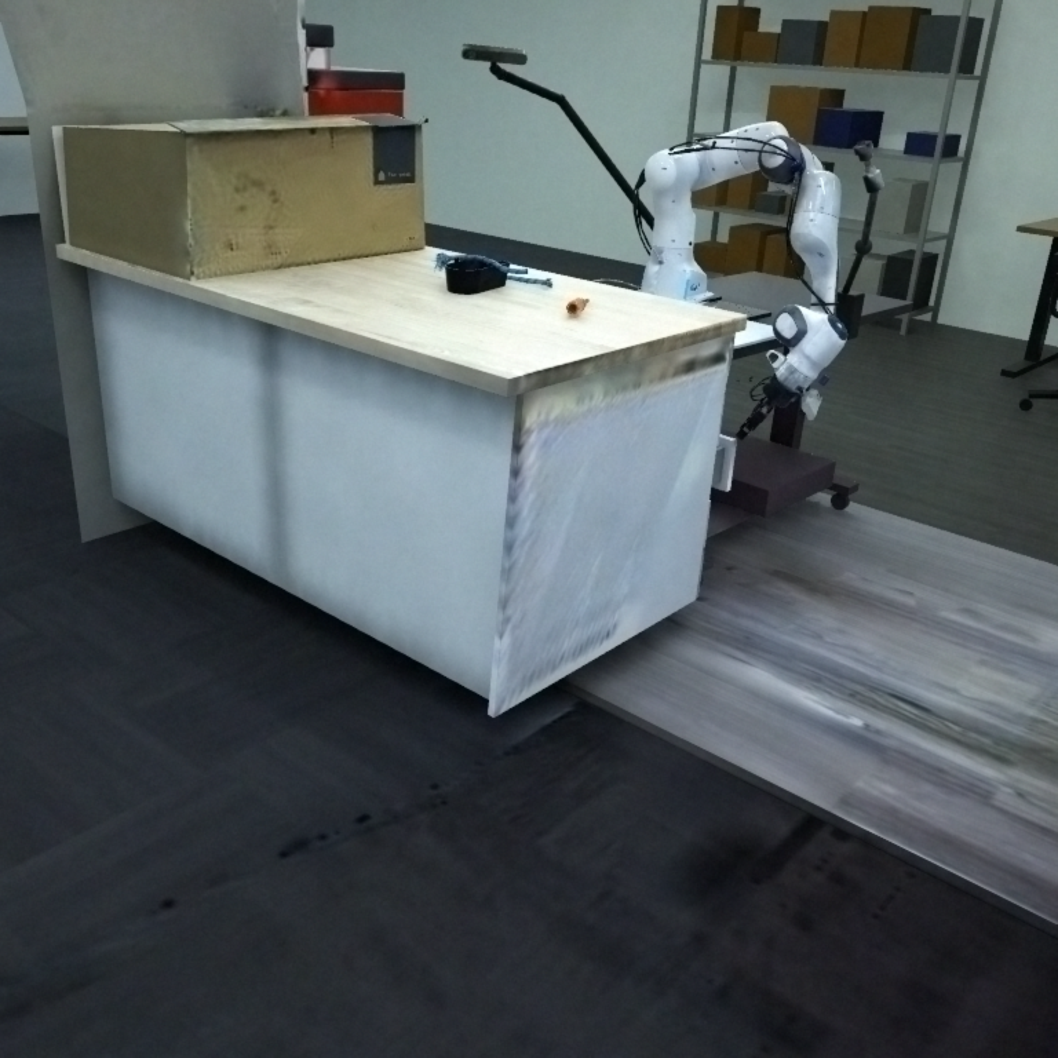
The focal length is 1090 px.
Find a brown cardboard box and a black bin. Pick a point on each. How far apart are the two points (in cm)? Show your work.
Brown cardboard box: pixel (314, 214), depth ≈ 272.3 cm
Black bin: pixel (462, 272), depth ≈ 250.1 cm
Offset in the image plane ≈ 43.2 cm
Depth offset = 272.3 − 250.1 = 22.2 cm
Straight-line distance = √(offset in the image plane² + depth offset²) = √(43.2² + 22.2²) = 48.6 cm
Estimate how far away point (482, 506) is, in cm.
216.2
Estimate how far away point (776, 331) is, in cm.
258.9
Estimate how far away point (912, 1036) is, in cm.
170.8
